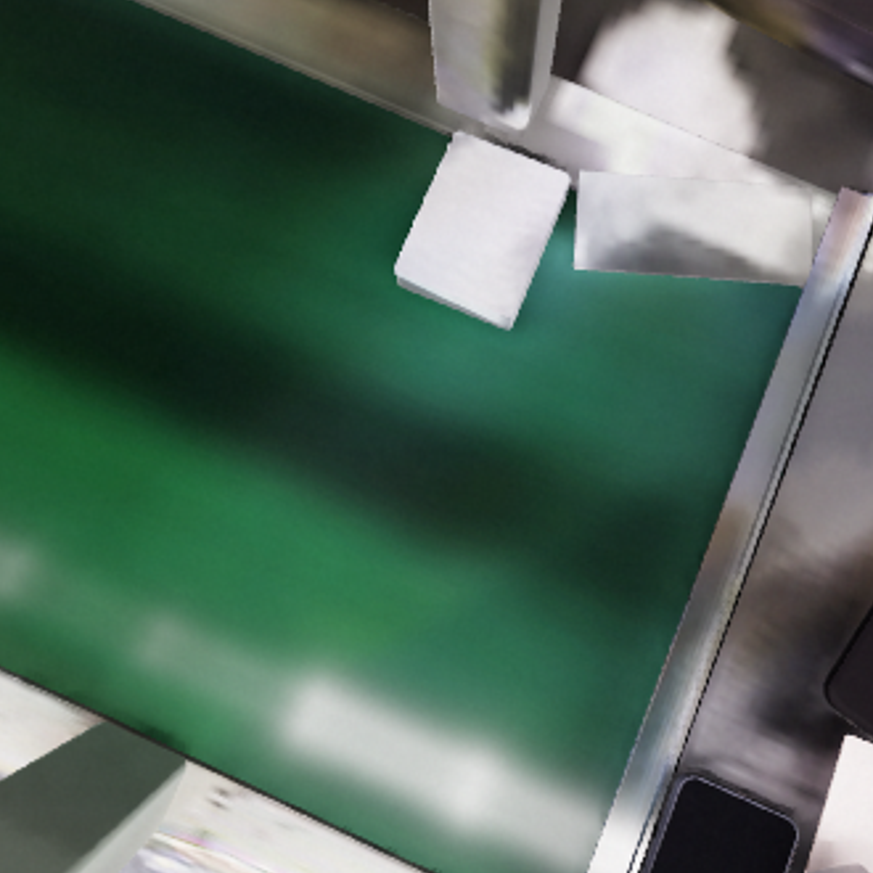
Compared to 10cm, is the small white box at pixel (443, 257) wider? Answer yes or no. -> No.
